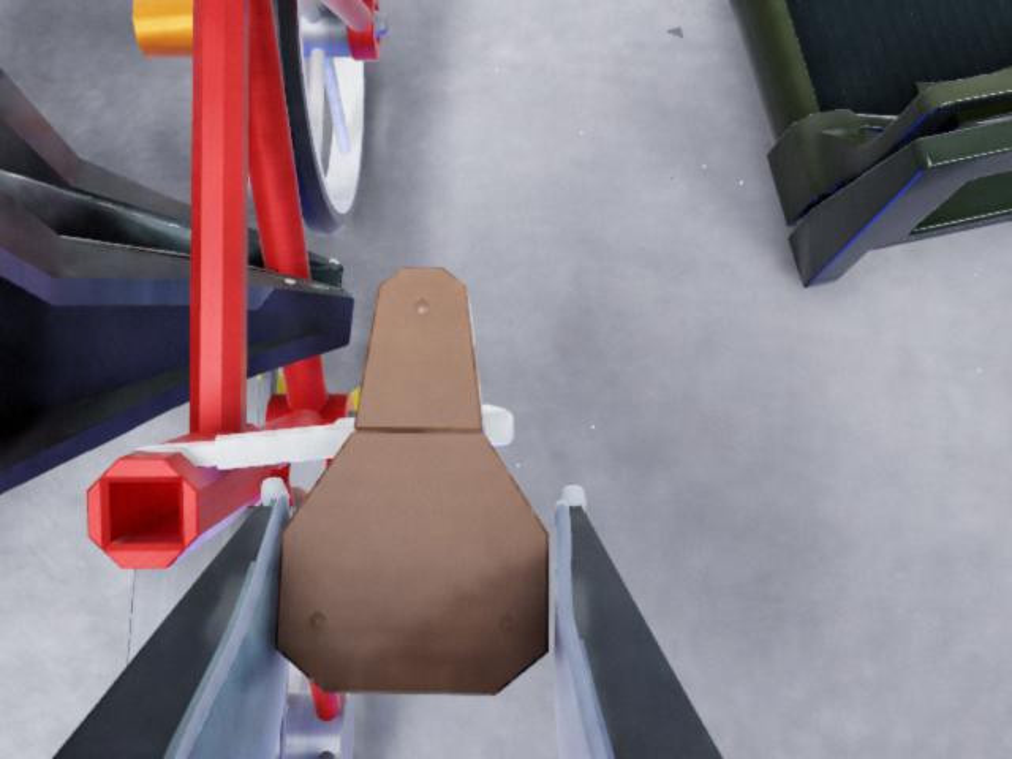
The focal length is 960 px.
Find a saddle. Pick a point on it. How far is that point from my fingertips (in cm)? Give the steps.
Where the fingertips would meet: pixel (423, 531), depth ≈ 10.2 cm
Saddle: pixel (405, 524), depth ≈ 9.3 cm
Ahead = object depth - fingertip depth = 9.3 - 10.2 = -0.9 cm
Right of the fingertips ≈ -0.1 cm
Down from the fingertips ≈ -0.2 cm
Total distance = √(ahead² + right² + down²) = √((-0.9)² + (-0.1)² + (-0.2)²) = 0.9 cm
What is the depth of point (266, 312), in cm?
19.4
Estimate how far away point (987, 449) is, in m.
0.261
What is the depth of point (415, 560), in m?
0.093
